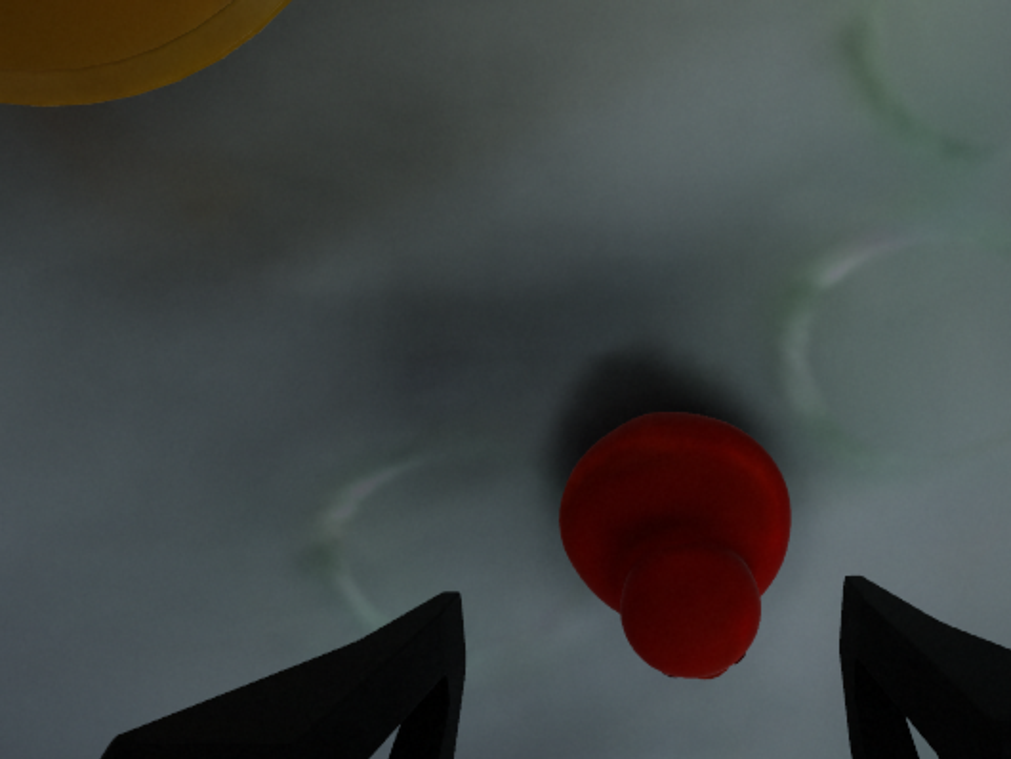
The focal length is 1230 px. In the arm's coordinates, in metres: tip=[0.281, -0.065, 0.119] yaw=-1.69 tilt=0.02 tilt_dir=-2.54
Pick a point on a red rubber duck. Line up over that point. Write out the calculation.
Red rubber duck: pixel (706, 550)
Where the gripper would land: (652, 464)
Offset right in the picture ≈ 0.011 m
Offset up in the picture ≈ -0.017 m
Picture right, in the arm's axes = (cos(yaw), sin(yaw)) = (cos(-1.69), sin(-1.69)) = (-0.119, -0.993)
Picture up, in the arm's axes = (-sin(yaw), cos(yaw)) = (0.993, -0.119)
Move = offset right · picture right + offset up · picture up = 0.011 · (-0.119, -0.993) + (-0.017) · (0.993, -0.119) = (-0.018, -0.009) m
Goal = tip + move = (0.281, -0.065) + (-0.018, -0.009) = (0.263, -0.074) m
Distance to move = √((-0.018)² + (-0.009)²) = 0.02012 m
Lined up already (within 0.02 m)? 0.02012 ≥ 0.02, so no
